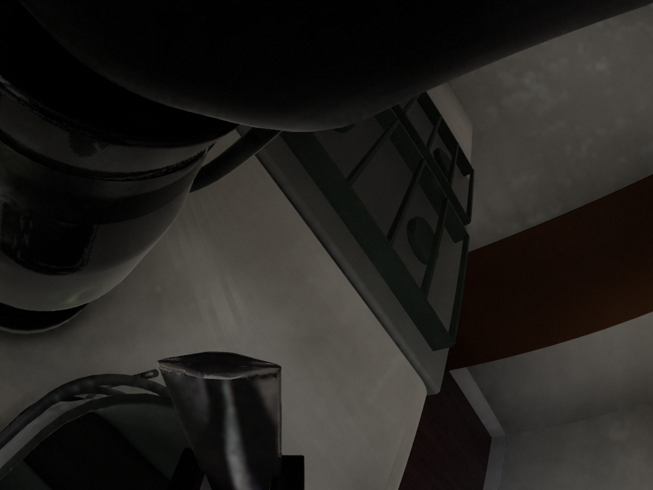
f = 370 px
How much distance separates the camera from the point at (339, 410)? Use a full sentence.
In camera coordinates, the point at (339, 410) has a depth of 14.1 inches.

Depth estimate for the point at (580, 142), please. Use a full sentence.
Measured from the camera, the point at (580, 142) is 56.8 inches away.

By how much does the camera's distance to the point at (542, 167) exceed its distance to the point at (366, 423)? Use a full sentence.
The range offset of the point at (542, 167) beyond the point at (366, 423) is 47.5 inches.

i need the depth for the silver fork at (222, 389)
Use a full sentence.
The distance between the lens and the silver fork at (222, 389) is 2.1 inches.

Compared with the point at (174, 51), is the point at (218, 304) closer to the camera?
no

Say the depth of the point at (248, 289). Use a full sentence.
The point at (248, 289) has a depth from the camera of 12.9 inches.

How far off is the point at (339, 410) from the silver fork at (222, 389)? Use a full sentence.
As the crow flies, the silver fork at (222, 389) to the point at (339, 410) is 13.5 inches.

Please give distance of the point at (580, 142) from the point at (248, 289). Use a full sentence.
The 3D distance between the point at (580, 142) and the point at (248, 289) comes to 69.6 inches.

